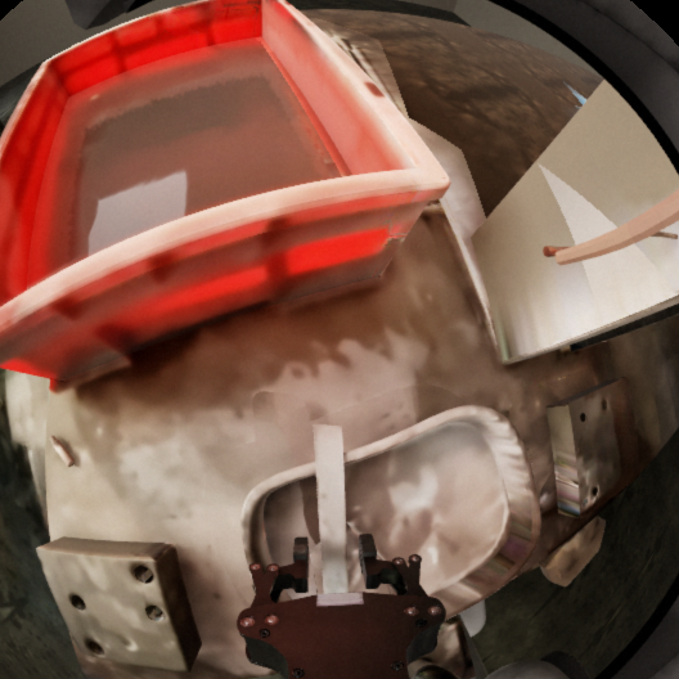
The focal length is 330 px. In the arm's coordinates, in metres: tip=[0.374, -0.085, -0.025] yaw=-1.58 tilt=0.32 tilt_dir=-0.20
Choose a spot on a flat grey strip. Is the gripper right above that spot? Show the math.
Flat grey strip: at (332, 455)
Going straight down, the gripper lands at: (333, 547)
Offset right in the image: about 0.001 m
Offset up in the image: about 0.058 m
Image right, in the arm's axes = (cos(yaw), sin(yaw)) = (cos(-1.58), sin(-1.58)) = (-0.009, -1.000)
Image up, in the arm's axes = (-sin(yaw), cos(yaw)) = (1.000, -0.009)
Move = offset right * image right + offset up * image up = 0.001 * (-0.009, -1.000) + 0.058 * (1.000, -0.009) = (0.058, -0.002) m
Target = tip + move = (0.374, -0.085) + (0.058, -0.002) = (0.432, -0.087) m
Length of the move = sqrt(0.058^2 + (-0.002)^2) = 0.058 m
Lined up (within 0.02 m)? 0.058 >= 0.02, so no
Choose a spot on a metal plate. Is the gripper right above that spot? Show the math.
Metal plate: at (581, 482)
Going straight down, the gripper lands at: (333, 547)
Offset right in the image: about 0.233 m
Offset up in the image: about 0.006 m
Image right, in the arm's axes = (cos(yaw), sin(yaw)) = (cos(-1.58), sin(-1.58)) = (-0.009, -1.000)
Image up, in the arm's axes = (-sin(yaw), cos(yaw)) = (1.000, -0.009)
Move = offset right * image right + offset up * image up = 0.233 * (-0.009, -1.000) + 0.006 * (1.000, -0.009) = (0.004, -0.233) m
Target = tip + move = (0.374, -0.085) + (0.004, -0.233) = (0.378, -0.318) m
Length of the move = sqrt(0.004^2 + (-0.233)^2) = 0.233 m
Lined up (within 0.02 m)? 0.233 >= 0.02, so no
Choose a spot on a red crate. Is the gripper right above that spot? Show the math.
Red crate: at (230, 197)
Going straight down, the gripper lands at: (333, 547)
Offset right in the image: about -0.067 m
Offset up in the image: about 0.238 m
Image right, in the arm's axes = (cos(yaw), sin(yaw)) = (cos(-1.58), sin(-1.58)) = (-0.009, -1.000)
Image up, in the arm's axes = (-sin(yaw), cos(yaw)) = (1.000, -0.009)
Move = offset right * image right + offset up * image up = -0.067 * (-0.009, -1.000) + 0.238 * (1.000, -0.009) = (0.239, 0.065) m
Target = tip + move = (0.374, -0.085) + (0.239, 0.065) = (0.613, -0.020) m
Length of the move = sqrt(0.239^2 + 0.065^2) = 0.248 m
Lined up (within 0.02 m)? 0.248 >= 0.02, so no
